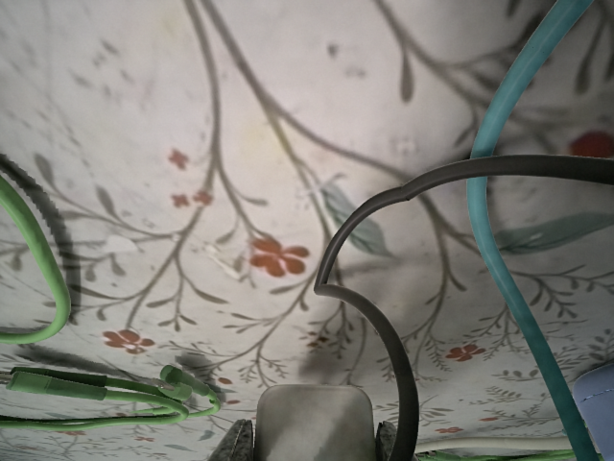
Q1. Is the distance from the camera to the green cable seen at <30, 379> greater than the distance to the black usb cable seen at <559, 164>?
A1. yes

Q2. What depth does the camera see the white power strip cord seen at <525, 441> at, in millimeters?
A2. 187 mm or so.

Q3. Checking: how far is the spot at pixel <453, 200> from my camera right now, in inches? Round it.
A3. 3 in, roughly.

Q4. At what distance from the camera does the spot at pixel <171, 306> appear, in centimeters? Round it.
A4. It's 10 cm away.

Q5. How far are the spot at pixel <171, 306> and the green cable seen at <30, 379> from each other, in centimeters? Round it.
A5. About 7 cm.

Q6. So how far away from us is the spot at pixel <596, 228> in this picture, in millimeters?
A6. Roughly 78 mm from the viewpoint.

